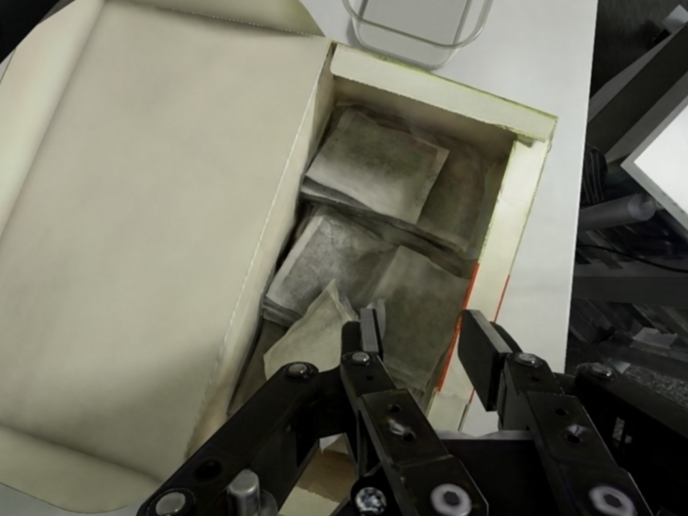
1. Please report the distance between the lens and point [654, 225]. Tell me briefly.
The camera is 728 mm from point [654, 225].
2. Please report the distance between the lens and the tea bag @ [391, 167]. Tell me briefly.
The camera is 262 mm from the tea bag @ [391, 167].
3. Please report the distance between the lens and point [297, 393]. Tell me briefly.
The camera is 103 mm from point [297, 393].
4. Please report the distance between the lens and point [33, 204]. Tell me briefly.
The camera is 216 mm from point [33, 204].
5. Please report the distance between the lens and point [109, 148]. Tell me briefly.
The camera is 219 mm from point [109, 148].
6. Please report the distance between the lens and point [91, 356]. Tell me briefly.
The camera is 210 mm from point [91, 356].
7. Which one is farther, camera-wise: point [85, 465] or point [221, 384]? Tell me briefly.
I think point [221, 384].
